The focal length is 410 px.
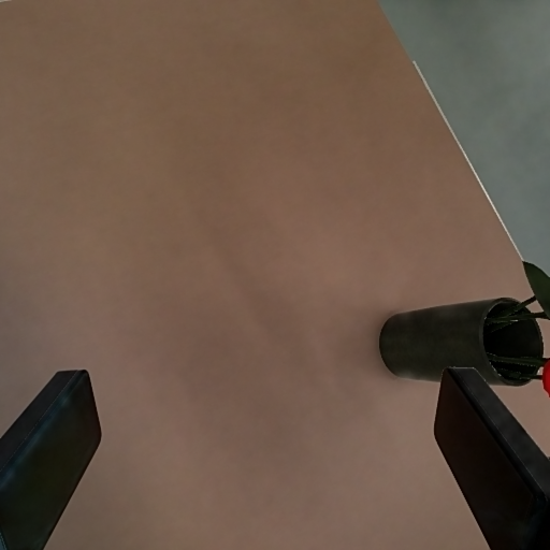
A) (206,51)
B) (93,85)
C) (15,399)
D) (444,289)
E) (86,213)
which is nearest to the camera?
(15,399)

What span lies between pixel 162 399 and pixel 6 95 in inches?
14.66

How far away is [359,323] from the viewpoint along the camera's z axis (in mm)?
549

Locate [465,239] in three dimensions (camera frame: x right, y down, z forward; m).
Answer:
(0.305, -0.057, 0.649)

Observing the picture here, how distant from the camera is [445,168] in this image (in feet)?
2.17

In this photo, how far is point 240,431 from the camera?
465 mm

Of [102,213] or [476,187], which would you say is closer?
[102,213]

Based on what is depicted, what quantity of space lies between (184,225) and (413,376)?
13.44 inches

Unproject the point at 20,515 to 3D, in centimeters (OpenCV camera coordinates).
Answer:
(-4.4, 4.2, 7.1)

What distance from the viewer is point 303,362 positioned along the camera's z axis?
50.9 centimetres

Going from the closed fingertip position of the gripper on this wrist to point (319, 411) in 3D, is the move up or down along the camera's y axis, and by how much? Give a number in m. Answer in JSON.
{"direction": "down", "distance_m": 0.143}

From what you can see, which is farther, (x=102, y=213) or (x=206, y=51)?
(x=206, y=51)

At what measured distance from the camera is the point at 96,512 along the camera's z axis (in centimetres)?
40.0

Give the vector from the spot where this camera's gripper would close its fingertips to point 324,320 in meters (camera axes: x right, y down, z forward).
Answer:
(0.068, 0.032, 0.416)

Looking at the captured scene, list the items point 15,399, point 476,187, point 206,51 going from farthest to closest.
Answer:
point 476,187
point 206,51
point 15,399

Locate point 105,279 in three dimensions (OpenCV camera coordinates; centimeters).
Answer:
(-18.5, 0.5, 44.4)

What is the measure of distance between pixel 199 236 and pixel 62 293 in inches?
6.31

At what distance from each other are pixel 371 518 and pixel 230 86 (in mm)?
584

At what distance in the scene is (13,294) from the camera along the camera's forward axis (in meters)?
0.41

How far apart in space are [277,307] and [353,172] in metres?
0.24

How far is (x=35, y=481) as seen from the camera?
0.248 ft

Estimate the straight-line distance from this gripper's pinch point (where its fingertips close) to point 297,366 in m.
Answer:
0.40

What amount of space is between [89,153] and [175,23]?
220 millimetres

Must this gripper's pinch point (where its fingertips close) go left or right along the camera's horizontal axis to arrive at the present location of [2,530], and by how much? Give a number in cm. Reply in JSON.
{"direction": "left", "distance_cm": 4.2}

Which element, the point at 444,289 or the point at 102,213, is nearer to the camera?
the point at 102,213

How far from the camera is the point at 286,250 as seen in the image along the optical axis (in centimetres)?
53.0

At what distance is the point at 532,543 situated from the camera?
0.221 ft
